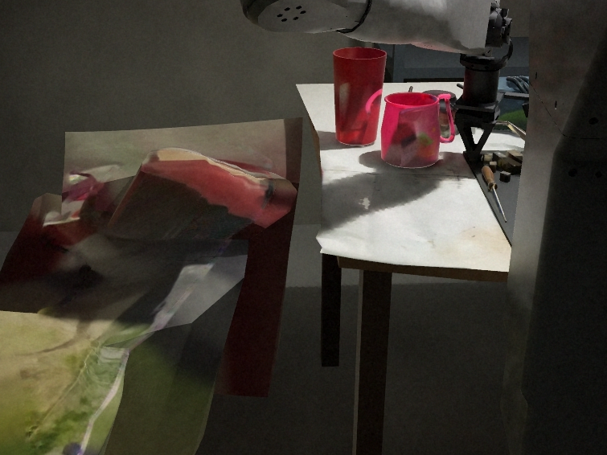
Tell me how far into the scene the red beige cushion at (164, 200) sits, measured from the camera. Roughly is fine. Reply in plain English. Estimated at 5 feet.
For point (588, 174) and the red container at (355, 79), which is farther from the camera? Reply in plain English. Looks like the red container at (355, 79).
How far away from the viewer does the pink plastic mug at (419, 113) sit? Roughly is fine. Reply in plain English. Maybe 4 feet.
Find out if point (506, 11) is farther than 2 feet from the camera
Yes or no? yes
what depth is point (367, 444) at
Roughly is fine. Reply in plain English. Roughly 5 feet.
